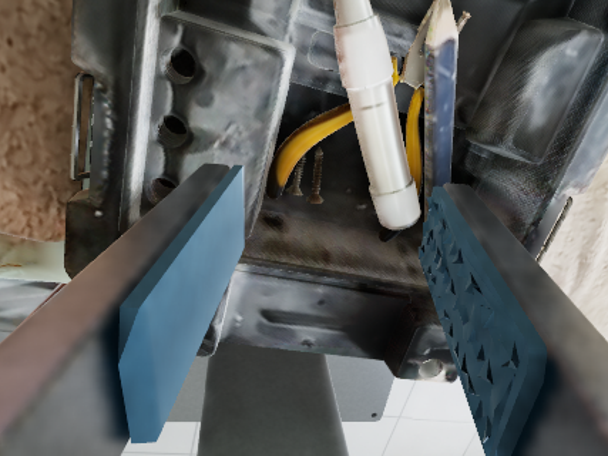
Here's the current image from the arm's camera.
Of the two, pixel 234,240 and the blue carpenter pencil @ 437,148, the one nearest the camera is pixel 234,240.
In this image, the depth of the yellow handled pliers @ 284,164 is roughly 19.6 centimetres.
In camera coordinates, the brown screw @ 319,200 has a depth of 21.4 centimetres.
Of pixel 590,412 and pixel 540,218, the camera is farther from pixel 540,218.
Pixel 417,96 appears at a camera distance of 18.4 centimetres.
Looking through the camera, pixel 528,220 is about 18.6 centimetres away.
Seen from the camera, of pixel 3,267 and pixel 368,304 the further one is pixel 3,267.
